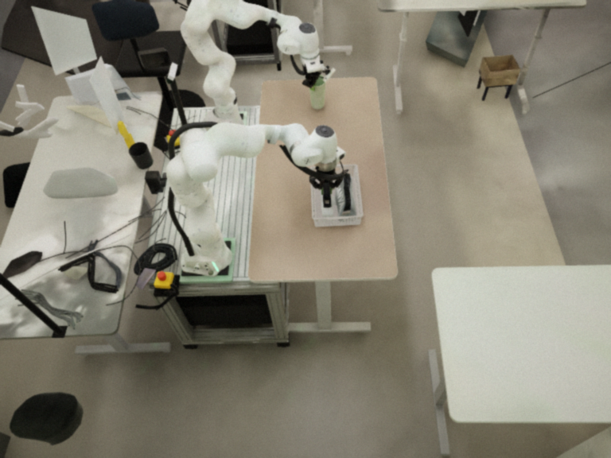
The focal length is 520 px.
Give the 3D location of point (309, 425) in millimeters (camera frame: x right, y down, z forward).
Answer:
(22, 990, 2624)

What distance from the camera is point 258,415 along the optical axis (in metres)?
2.664

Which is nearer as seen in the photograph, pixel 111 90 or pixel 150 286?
pixel 150 286

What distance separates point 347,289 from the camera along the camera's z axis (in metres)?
3.044

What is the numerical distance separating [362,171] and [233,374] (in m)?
1.295

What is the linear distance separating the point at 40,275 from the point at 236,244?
84.0 cm

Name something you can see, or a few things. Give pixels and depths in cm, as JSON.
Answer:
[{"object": "pen cup", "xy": [138, 153], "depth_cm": 252.6}, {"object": "emergency stop button", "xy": [167, 281], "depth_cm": 219.5}]

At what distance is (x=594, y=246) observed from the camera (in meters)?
3.121

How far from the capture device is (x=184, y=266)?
226.9cm

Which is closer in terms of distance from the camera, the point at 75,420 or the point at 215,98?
the point at 75,420

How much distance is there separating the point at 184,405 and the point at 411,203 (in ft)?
6.013

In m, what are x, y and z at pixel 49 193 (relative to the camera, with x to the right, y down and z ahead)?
(-1.188, -0.164, 2.413)

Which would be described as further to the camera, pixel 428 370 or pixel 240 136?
pixel 428 370

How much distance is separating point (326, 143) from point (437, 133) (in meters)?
2.042

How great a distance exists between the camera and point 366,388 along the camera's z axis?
2713 millimetres

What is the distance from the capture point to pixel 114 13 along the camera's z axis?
296.1 cm

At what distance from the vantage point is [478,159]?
3.547 metres

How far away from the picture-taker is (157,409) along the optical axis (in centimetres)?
270.6
